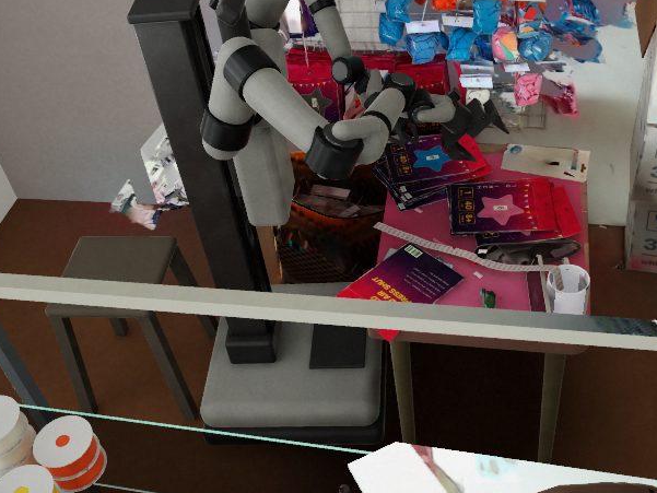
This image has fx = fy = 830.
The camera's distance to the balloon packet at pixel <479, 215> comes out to 192 centimetres.
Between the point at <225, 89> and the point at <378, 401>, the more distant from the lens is the point at <378, 401>.
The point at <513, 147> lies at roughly 212 centimetres from the camera.
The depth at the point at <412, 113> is 164 centimetres.
